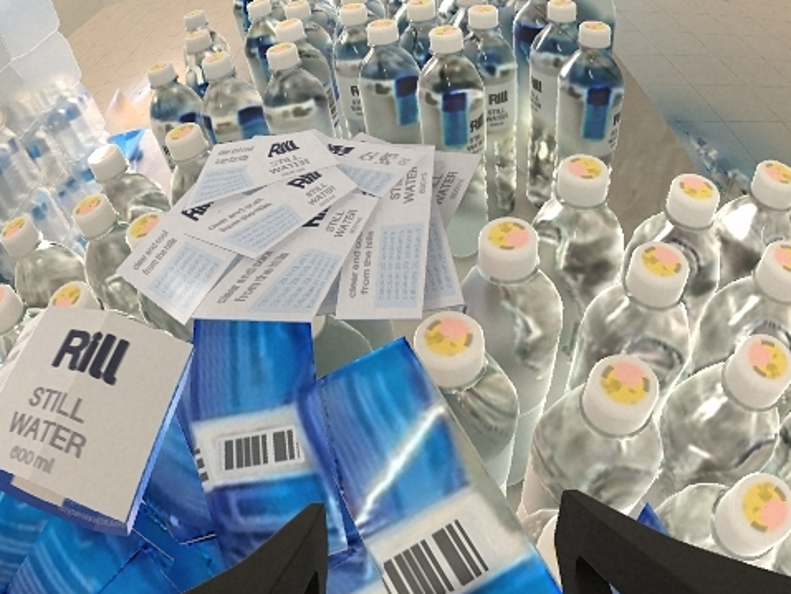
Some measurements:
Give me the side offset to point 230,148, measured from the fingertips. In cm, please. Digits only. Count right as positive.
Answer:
-10.5
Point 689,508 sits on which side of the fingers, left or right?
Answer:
right
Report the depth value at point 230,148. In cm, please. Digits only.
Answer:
28.9
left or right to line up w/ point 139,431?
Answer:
left
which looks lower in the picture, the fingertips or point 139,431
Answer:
the fingertips
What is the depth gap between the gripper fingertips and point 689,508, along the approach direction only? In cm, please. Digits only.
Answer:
6.4
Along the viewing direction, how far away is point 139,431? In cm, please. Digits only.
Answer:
12.5
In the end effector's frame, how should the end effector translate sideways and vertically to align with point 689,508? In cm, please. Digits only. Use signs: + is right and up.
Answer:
[10.6, -5.9]
